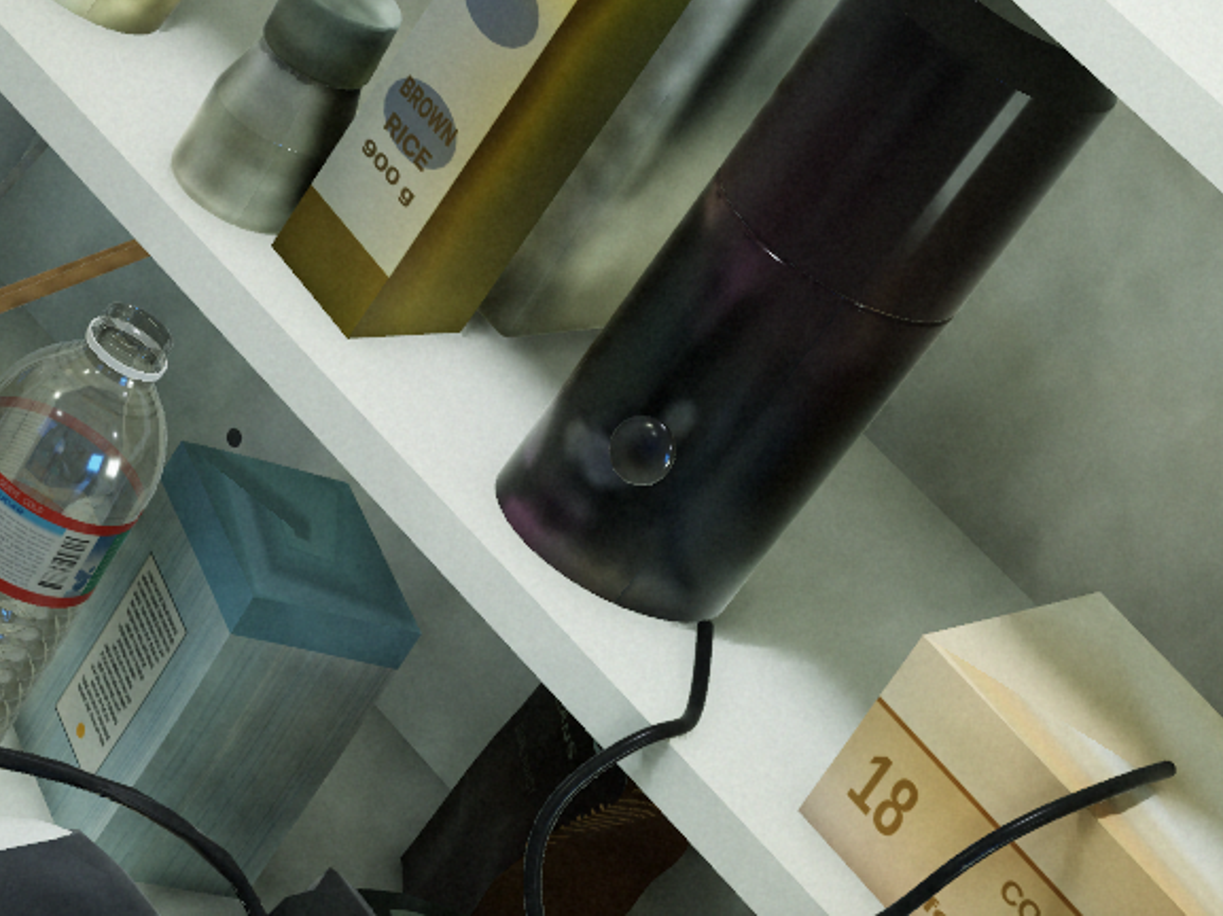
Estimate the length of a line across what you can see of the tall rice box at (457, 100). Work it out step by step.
Physical size ≈ 7.1 cm
Endpoints: (394, 56), (567, 176)
Size in pixels = √((567 - 394)² + (176 - 56)²) = 211 px
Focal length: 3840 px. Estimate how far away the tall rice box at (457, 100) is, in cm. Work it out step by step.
Distance = focal length × physical size / size in pixels = 3840 × 7.1 / 211 = 129.2 cm
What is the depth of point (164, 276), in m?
1.565
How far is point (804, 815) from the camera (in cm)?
114.5
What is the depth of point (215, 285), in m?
1.223
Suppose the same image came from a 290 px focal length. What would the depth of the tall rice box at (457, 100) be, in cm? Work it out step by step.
Distance = focal length × physical size / size in pixels = 290 × 7.1 / 211 = 9.8 cm
